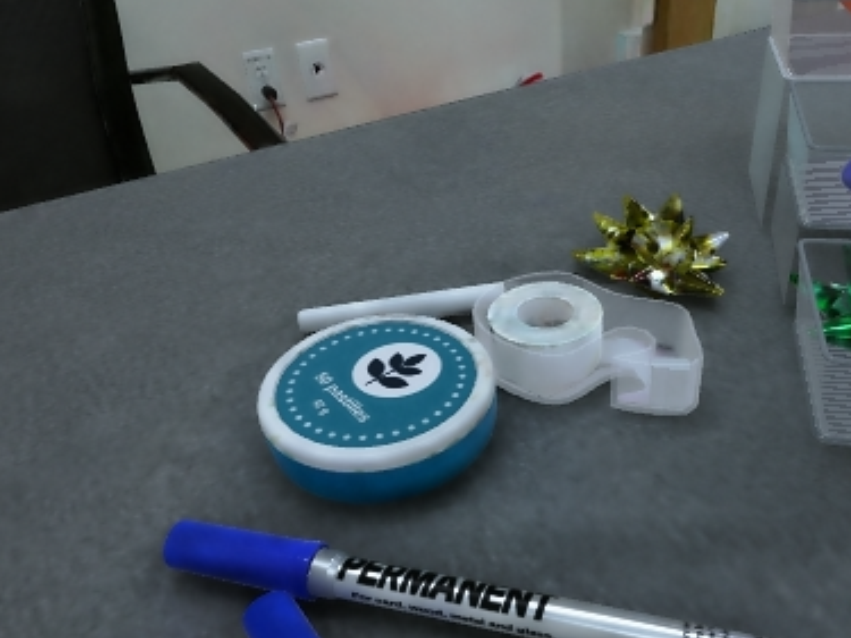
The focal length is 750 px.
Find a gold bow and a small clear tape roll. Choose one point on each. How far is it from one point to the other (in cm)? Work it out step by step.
Gold bow: at (643, 257), depth ≈ 31.9 cm
Small clear tape roll: at (566, 328), depth ≈ 26.5 cm
Offset in the image plane ≈ 5.0 cm
Depth offset = 31.9 - 26.5 = 5.4 cm
Distance = sqrt(offset in the image plane^2 + depth offset^2) = sqrt(5.0^2 + 5.4^2) = 7.4 cm
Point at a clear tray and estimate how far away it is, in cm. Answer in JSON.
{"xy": [843, 175], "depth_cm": 26.6}
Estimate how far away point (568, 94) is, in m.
0.537
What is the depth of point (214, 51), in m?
1.514
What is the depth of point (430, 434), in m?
0.223
